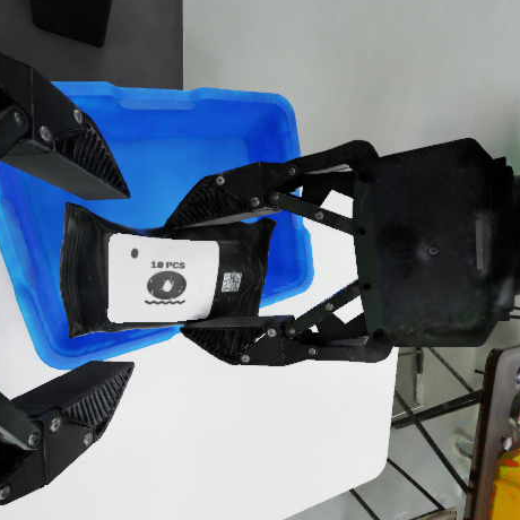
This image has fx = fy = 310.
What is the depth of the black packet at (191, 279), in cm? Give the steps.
Real size ≈ 12.9 cm
Edges: (60, 269), (264, 285)
Size in the image = √((264 - 60)² + (285 - 269)²) = 205 px
Distance = focal length × real size / size in the image = 310 × 12.9 / 205 = 19.5 cm
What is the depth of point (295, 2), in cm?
130.2
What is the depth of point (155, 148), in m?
0.371
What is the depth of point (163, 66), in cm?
84.5
